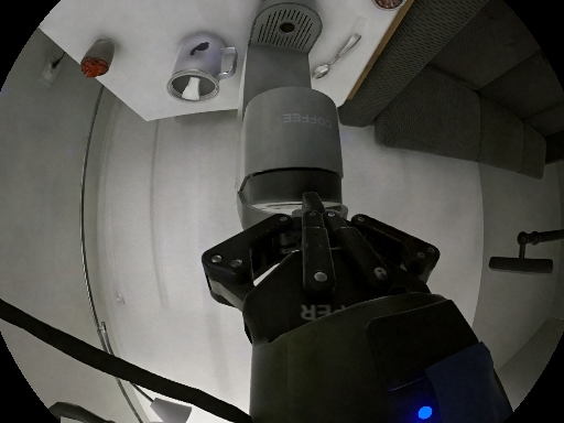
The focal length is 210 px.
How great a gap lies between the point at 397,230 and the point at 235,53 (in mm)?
349

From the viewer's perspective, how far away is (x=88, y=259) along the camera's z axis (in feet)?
1.995

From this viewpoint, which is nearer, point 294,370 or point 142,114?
point 294,370

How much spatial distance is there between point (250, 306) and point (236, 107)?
22.85 inches

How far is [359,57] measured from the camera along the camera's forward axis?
1.075 ft

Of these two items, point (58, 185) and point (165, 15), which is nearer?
point (165, 15)

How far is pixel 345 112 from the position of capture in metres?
0.694

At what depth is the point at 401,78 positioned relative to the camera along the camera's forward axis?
16.88 inches

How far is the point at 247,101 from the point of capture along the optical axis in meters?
0.268

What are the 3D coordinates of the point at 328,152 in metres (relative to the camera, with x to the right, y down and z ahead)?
(0.042, -0.053, 0.183)

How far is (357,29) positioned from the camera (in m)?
0.251

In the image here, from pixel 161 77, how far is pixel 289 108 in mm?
386

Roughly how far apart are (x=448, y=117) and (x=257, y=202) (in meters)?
0.837

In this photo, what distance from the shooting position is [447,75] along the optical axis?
1.777 ft

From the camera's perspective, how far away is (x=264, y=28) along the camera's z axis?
237 mm

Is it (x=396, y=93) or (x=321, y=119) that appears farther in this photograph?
(x=396, y=93)

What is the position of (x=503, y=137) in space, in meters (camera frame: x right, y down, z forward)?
(1.120, -0.375, 0.588)
